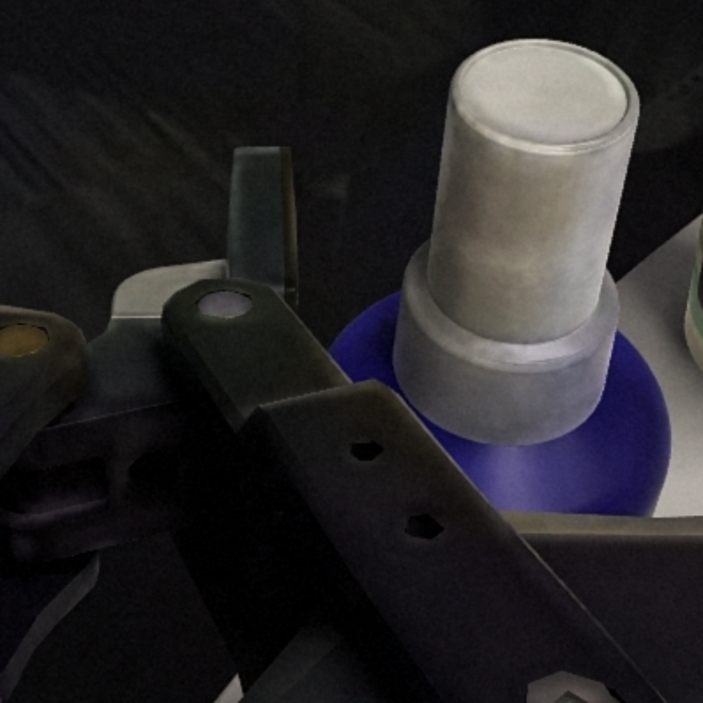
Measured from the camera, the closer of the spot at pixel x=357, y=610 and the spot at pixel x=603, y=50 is the spot at pixel x=357, y=610.
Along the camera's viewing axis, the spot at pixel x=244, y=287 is 13 cm out.
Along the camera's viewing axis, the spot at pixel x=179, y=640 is 113 cm out.
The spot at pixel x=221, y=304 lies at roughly 12 cm from the camera.
